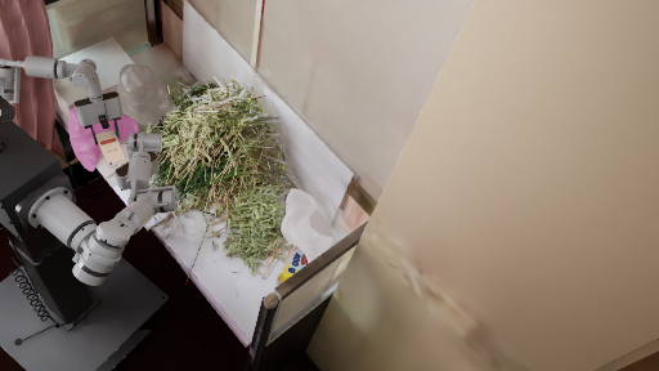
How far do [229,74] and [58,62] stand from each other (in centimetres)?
65.9

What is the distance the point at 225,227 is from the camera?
2.283m

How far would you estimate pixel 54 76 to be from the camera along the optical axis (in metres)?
2.005

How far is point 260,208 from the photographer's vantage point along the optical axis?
89.70 inches

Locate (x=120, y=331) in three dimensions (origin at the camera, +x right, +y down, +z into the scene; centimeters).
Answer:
(-87.4, 61.0, 244.0)

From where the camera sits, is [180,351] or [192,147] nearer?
[192,147]

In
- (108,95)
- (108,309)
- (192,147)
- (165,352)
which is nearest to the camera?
(108,95)

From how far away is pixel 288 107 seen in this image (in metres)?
2.197

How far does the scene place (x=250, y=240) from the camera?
224.9 centimetres

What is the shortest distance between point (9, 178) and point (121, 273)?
115.8cm

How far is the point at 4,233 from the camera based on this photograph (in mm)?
2869

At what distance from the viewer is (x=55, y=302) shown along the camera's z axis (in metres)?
2.204

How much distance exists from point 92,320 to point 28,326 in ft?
0.791

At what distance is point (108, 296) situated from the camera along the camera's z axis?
2.509 m

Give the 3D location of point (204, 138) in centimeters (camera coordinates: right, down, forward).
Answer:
(-49.0, -18.4, 228.2)

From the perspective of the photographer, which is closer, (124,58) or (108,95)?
(108,95)

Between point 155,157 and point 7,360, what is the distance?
4.071 feet

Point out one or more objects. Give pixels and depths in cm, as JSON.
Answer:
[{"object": "smartphone", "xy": [115, 147], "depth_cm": 226.2}, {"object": "plastic bag", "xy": [306, 215], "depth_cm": 222.2}]
